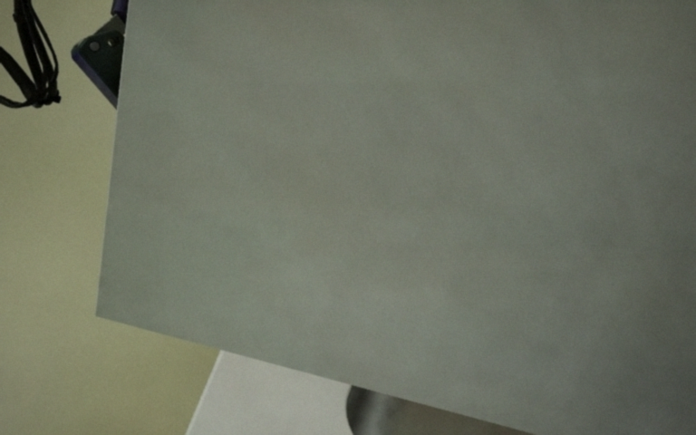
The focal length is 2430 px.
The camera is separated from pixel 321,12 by 104.0cm.
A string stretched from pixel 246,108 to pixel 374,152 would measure 6.2cm.
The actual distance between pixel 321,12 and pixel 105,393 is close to 176.9cm.
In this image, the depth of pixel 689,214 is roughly 110.4cm.
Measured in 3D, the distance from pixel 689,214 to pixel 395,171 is 13.7cm.
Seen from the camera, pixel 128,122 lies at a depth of 114.3cm.
